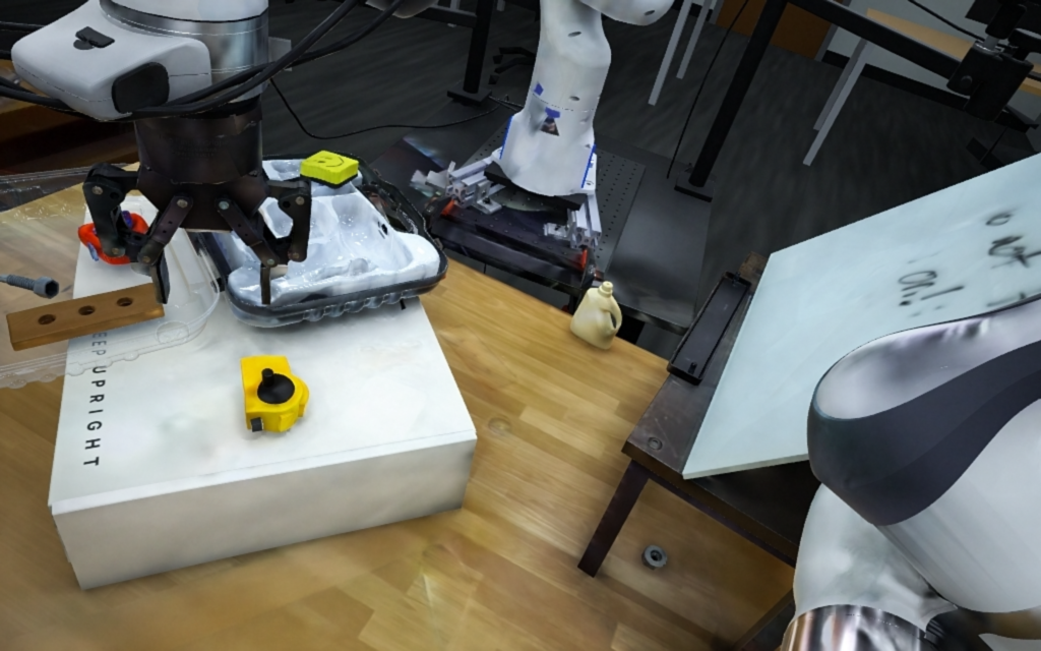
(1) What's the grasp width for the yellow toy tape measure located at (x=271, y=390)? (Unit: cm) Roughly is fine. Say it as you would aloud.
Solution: Five centimetres.
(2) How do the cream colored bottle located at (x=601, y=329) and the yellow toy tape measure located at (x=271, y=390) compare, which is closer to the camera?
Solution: The yellow toy tape measure.
